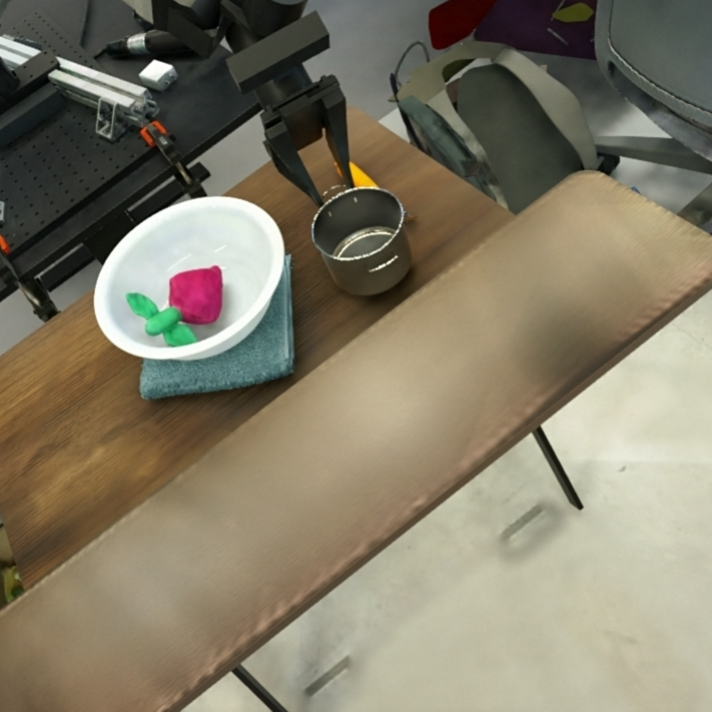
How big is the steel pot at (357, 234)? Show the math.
Physical span ≈ 11.2 cm
Edge pixels: (350, 189), (371, 294)
Apparent span = √((371 - 350)² + (294 - 189)²) = 107 px
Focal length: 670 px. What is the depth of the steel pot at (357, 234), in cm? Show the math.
Depth = focal length × physical span / apparent span = 670 × 11.2 / 107 = 70.1 cm
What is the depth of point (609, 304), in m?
0.47
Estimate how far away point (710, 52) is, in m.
0.91
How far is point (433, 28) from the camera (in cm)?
151.7
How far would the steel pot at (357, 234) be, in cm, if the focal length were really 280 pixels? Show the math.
Depth = focal length × physical span / apparent span = 280 × 11.2 / 107 = 29.3 cm
